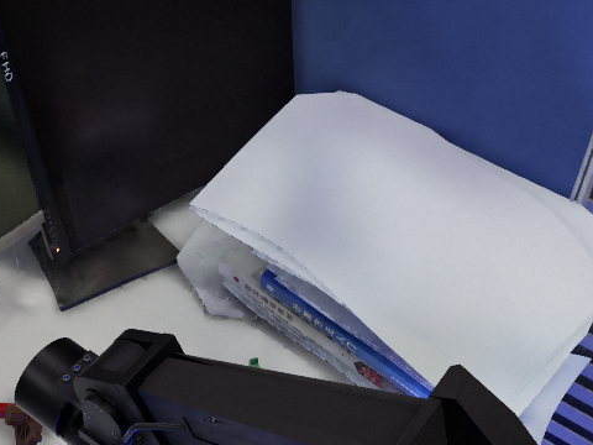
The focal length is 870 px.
1. Depth reading at the papers at 394,193? [cm] Just the number.
90.7
2. How far does the blue book at 391,373 lie from the point of view of this shot? [cm] Just the number.
82.8
3. dist the spot at pixel 313,436 to the spot at pixel 6,261? [cm] Just the number.
66.4
4. Please tell me the depth of the booklets at 356,377 as seen from the camera. [cm] Just the number.
87.4
5. Between the booklets at 356,377 and the papers at 394,193, how far is it? [cm] Just the number.
19.3
6. Find the distance between the spot at pixel 313,436 and the camera. [cm] Just the number.
42.8
7. How far away does the spot at pixel 552,127 sit from the point where this was shot? [cm] Just the number.
87.5
